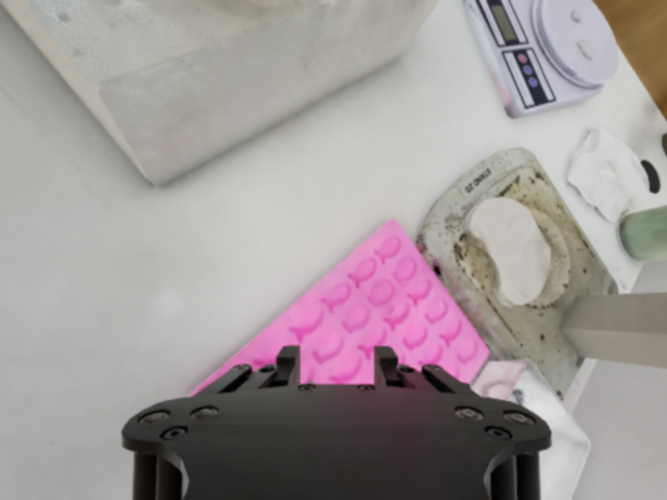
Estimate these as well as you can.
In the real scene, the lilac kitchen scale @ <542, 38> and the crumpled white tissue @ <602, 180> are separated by 19.2 cm, point to point.
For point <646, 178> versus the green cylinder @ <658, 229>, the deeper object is point <646, 178>.
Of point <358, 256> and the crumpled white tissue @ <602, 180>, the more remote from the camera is the crumpled white tissue @ <602, 180>.
